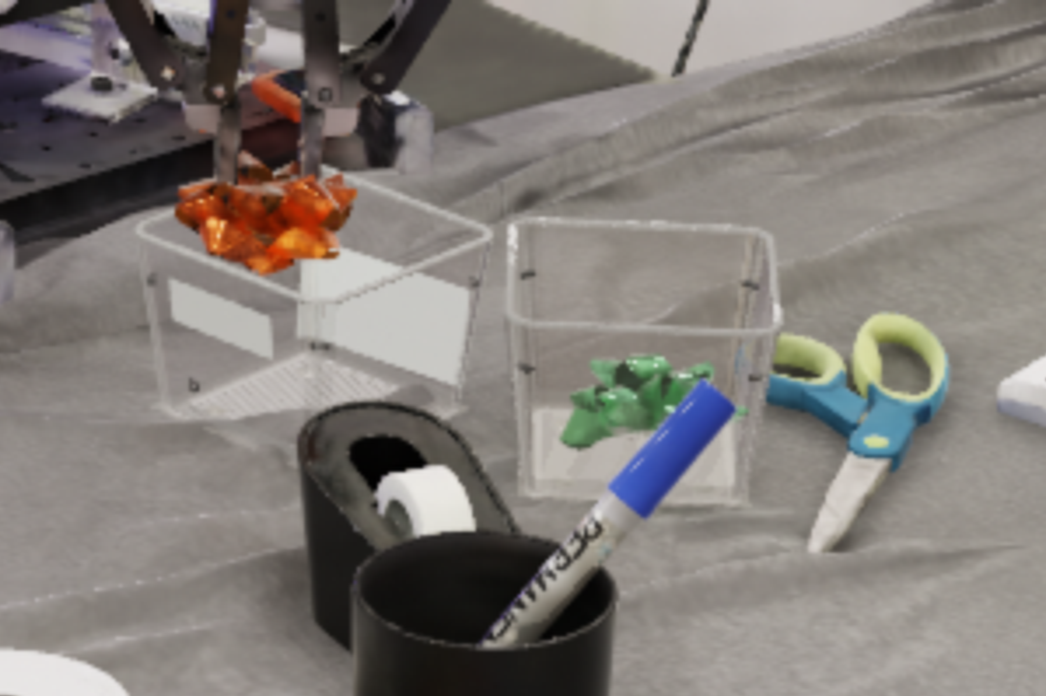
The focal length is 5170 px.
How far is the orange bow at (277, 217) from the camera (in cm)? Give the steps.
Real size: about 5.8 cm
Edges: (178, 193), (335, 232)
Size in the image = sqrt((335 - 178)^2 + (232 - 193)^2) = 162 px
Distance from the camera = focal length * real size / size in the image = 5170 * 5.8 / 162 = 185.1 cm
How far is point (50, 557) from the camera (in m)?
1.853
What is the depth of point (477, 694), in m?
1.588
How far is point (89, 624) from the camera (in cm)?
180.1
